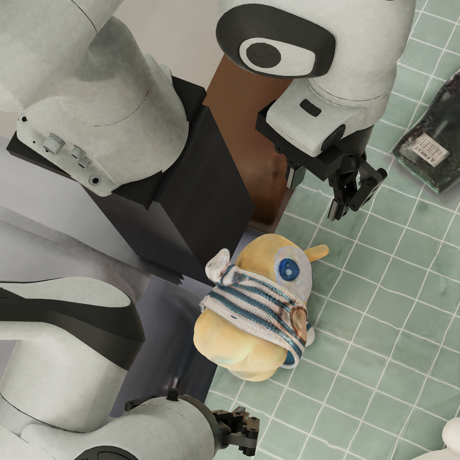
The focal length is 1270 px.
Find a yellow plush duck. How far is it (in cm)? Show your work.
Location: (246, 323)
Endpoints: (245, 379), (272, 233)
Size in the image = √((272 − 245)² + (379 − 233)²) = 148 px
True size ≈ 16.9 cm
Depth = focal length × true size ÷ size in the image = 1270 × 16.9 ÷ 148 = 145.0 cm
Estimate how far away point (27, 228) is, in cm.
165.0
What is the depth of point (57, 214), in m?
2.026
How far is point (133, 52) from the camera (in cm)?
139.6
